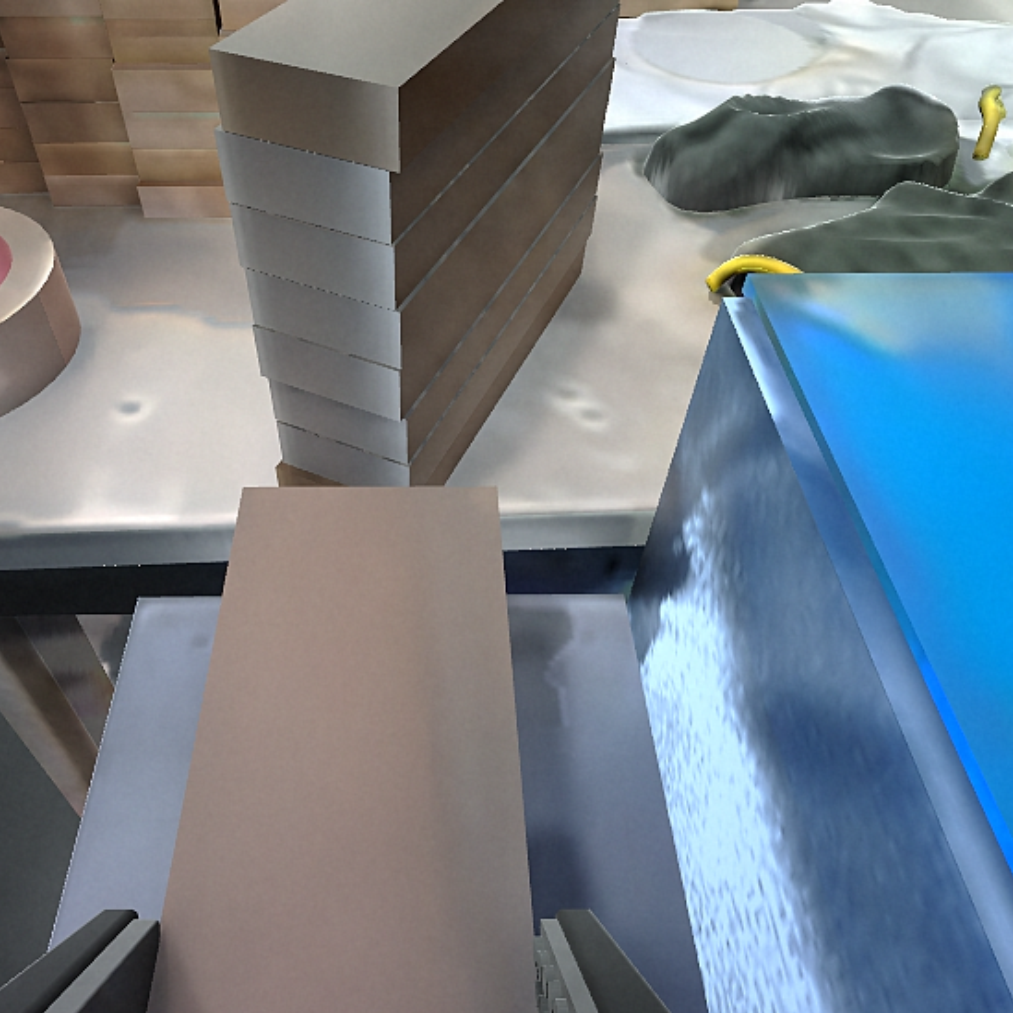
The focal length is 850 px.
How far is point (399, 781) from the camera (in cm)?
11.5
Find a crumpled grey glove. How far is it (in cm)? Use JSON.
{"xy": [702, 165], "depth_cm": 40.2}
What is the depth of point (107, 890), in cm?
18.0
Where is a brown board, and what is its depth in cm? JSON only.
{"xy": [104, 161], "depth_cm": 39.4}
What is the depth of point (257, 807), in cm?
11.2
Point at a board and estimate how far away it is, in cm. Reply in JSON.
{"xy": [375, 427], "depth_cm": 24.2}
